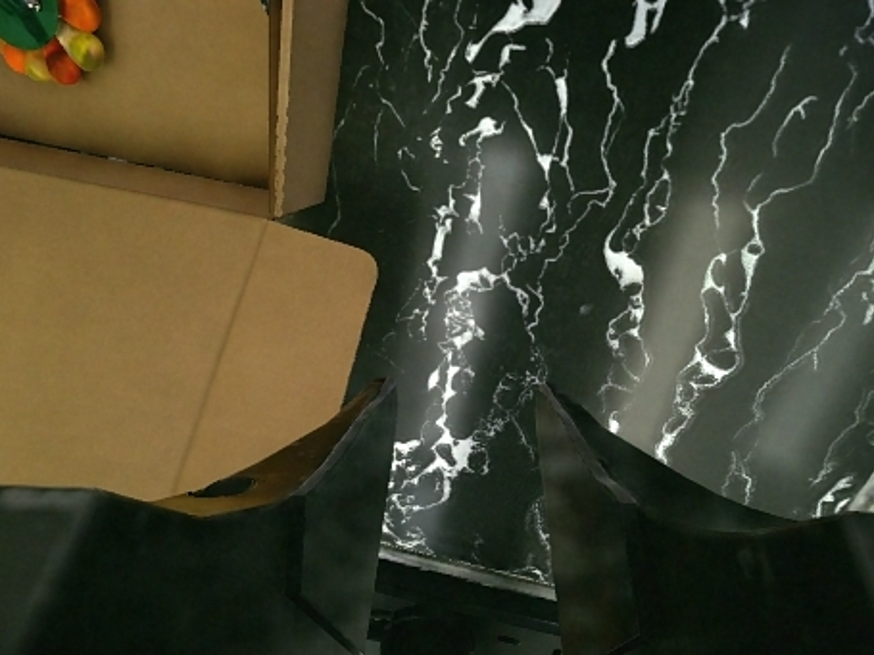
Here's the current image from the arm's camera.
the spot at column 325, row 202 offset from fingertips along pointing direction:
16.3 centimeters
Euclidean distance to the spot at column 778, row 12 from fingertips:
23.3 centimeters
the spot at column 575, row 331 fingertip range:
18.3 centimeters
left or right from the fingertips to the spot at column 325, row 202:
left
